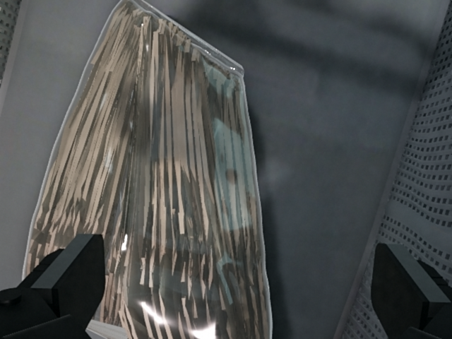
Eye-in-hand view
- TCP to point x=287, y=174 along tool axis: 15.5 cm.
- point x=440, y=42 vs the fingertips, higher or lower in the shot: Higher.
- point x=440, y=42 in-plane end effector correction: Right 12.7 cm, up 7.1 cm.
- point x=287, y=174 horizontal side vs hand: Right.
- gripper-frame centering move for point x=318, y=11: Right 5.1 cm, up 9.0 cm.
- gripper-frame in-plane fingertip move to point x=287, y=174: Right 3.2 cm, down 1.3 cm.
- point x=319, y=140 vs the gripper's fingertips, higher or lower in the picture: Higher.
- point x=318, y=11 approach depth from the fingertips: 17.8 cm.
